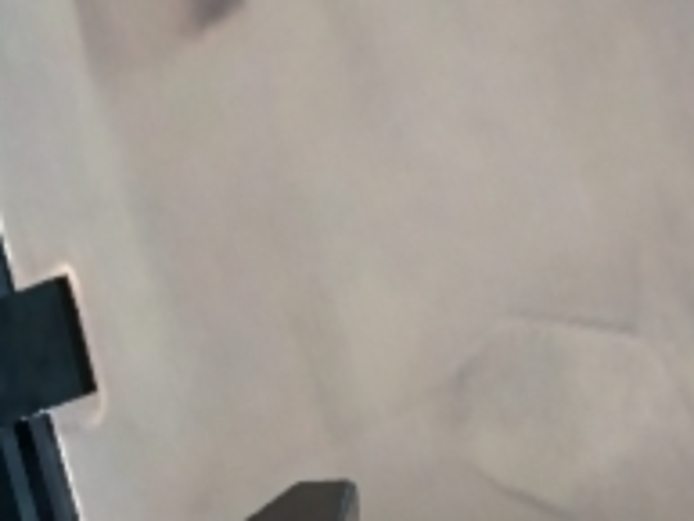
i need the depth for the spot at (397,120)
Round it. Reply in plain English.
Somewhere near 29 cm.

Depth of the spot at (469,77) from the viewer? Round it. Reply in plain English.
Close to 28 cm.

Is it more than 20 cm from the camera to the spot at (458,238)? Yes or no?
yes

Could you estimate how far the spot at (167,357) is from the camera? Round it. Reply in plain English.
Its depth is about 34 cm.

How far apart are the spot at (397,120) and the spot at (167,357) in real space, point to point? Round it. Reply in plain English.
About 8 cm apart.

